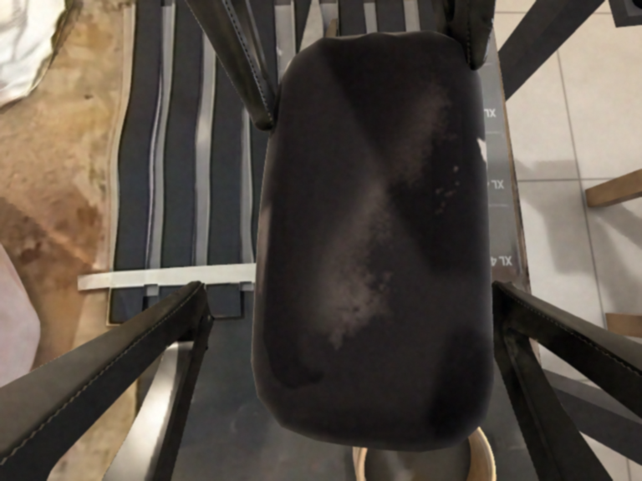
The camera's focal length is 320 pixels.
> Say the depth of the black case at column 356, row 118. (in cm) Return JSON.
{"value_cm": 8.1}
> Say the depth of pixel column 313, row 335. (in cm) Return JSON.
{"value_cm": 7.0}
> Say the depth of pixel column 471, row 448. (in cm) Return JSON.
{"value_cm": 22.9}
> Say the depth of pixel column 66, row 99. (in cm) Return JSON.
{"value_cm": 27.3}
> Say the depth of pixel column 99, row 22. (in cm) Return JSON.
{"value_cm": 28.4}
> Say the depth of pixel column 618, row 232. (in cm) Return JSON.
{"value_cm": 67.8}
